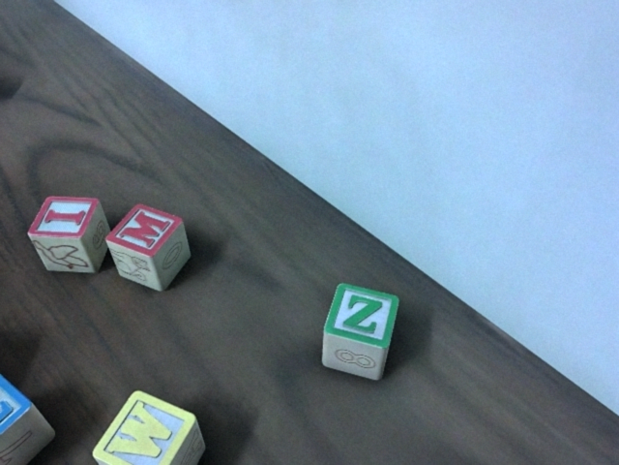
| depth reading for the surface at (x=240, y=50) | 33.6 centimetres |
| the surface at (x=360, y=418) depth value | 25.3 centimetres |
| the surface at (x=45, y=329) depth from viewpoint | 28.3 centimetres |
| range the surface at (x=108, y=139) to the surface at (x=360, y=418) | 26.3 centimetres |
